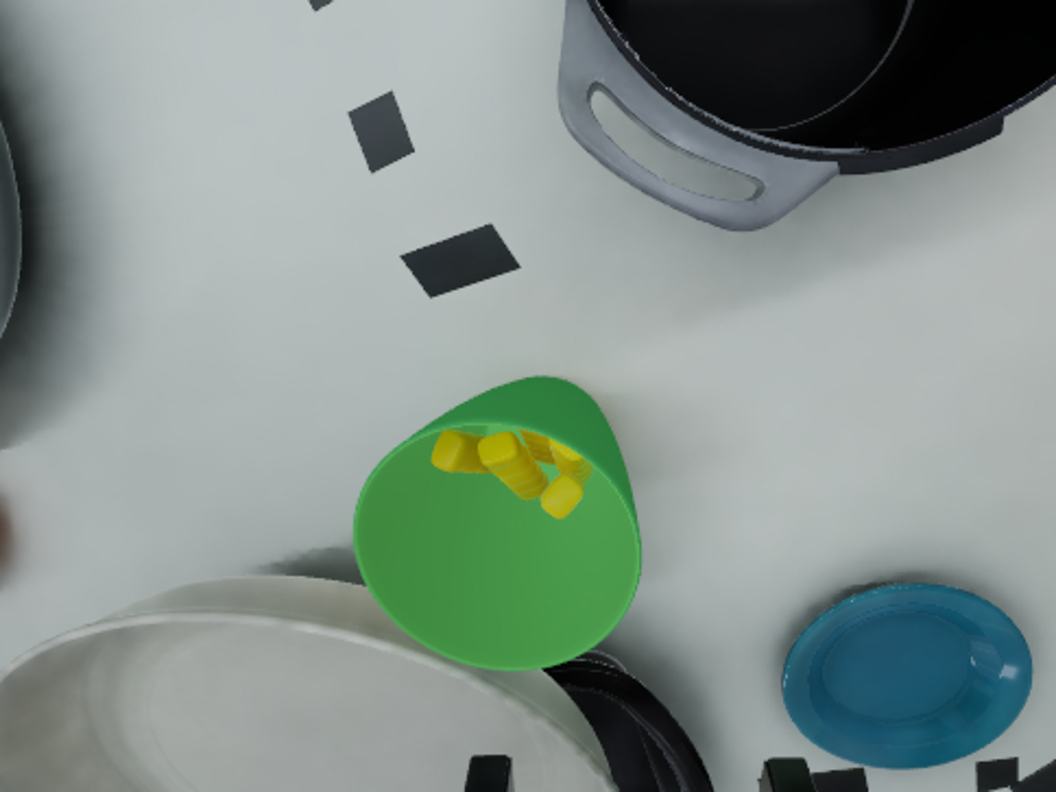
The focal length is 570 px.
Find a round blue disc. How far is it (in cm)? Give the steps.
Pixel: (917, 686)
Edges: (781, 676), (1031, 676)
Span in the image = 1031 − 781 = 250 px
Physical span ≈ 9.8 cm
Distance from the camera = focal length × physical span ÷ span in the image = 570 × 9.8 ÷ 250 = 22.3 cm
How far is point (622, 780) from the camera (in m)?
0.280
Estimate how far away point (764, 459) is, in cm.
22.0
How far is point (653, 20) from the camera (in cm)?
17.2
